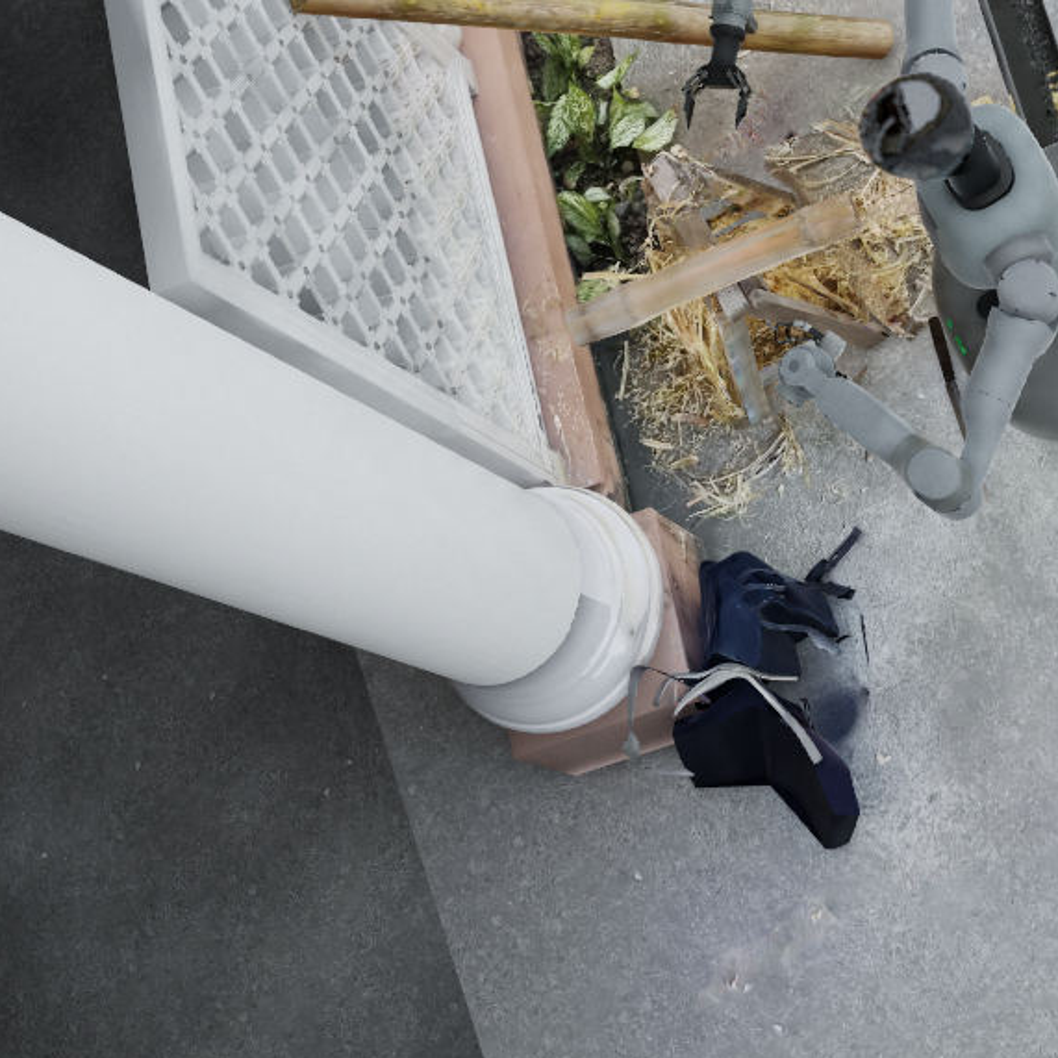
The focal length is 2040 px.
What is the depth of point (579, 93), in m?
4.50
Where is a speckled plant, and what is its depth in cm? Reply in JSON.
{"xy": [579, 117], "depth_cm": 454.6}
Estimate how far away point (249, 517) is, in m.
2.79
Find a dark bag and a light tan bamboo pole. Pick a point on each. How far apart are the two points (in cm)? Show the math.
Dark bag: at (799, 756), depth ≈ 394.1 cm
Light tan bamboo pole: at (755, 254), depth ≈ 385.4 cm
Gap across the image ≈ 96.3 cm
Depth gap = 394.1 - 385.4 = 8.7 cm
Total distance = sqrt(gap across the image^2 + depth gap^2) = sqrt(96.3^2 + 8.7^2) = 96.7 cm
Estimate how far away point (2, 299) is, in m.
2.30
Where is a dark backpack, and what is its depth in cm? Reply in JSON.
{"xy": [734, 603], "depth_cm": 388.3}
